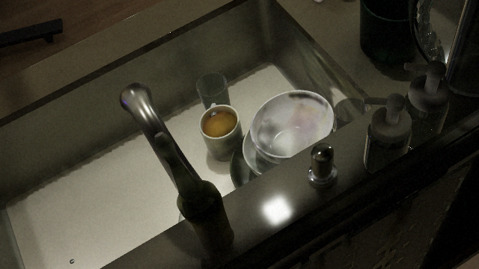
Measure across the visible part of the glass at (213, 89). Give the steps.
Physical size ≈ 6.4 cm
Endpoints: (198, 93), (227, 87)
Apparent size = √((227 - 198)² + (93 - 87)²) = 30 px
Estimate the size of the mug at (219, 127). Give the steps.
Physical size ≈ 12.8 cm
Endpoints: (214, 103), (227, 161)
Apparent size = √((227 - 214)² + (161 - 103)²) = 59 px
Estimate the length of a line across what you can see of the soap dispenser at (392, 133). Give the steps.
Physical size ≈ 6.1 cm
Endpoints: (366, 133), (411, 133)
Apparent size = 411 - 366 = 45 px
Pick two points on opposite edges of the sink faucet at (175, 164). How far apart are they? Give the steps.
Physical size ≈ 9.0 cm
Endpoints: (159, 132), (193, 198)
Apparent size = √((193 - 159)² + (198 - 132)²) = 74 px
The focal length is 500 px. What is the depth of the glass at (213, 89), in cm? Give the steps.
Depth = focal length × physical size / apparent size = 500 × 6.4 / 30 = 106.7 cm
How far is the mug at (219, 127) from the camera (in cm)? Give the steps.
Depth = focal length × physical size / apparent size = 500 × 12.8 / 59 = 108.5 cm
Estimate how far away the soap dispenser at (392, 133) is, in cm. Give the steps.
Depth = focal length × physical size / apparent size = 500 × 6.1 / 45 = 67.8 cm
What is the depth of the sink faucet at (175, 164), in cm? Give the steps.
Depth = focal length × physical size / apparent size = 500 × 9.0 / 74 = 60.8 cm
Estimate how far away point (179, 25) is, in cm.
102.4
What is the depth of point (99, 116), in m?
1.092
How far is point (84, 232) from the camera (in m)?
1.046
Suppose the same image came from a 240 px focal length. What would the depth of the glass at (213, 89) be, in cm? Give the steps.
Depth = focal length × physical size / apparent size = 240 × 6.4 / 30 = 51.2 cm
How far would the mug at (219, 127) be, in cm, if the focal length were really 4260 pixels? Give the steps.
Depth = focal length × physical size / apparent size = 4260 × 12.8 / 59 = 924.2 cm
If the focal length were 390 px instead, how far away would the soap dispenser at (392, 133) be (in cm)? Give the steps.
Depth = focal length × physical size / apparent size = 390 × 6.1 / 45 = 52.9 cm
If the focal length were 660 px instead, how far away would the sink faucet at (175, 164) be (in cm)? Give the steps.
Depth = focal length × physical size / apparent size = 660 × 9.0 / 74 = 80.3 cm
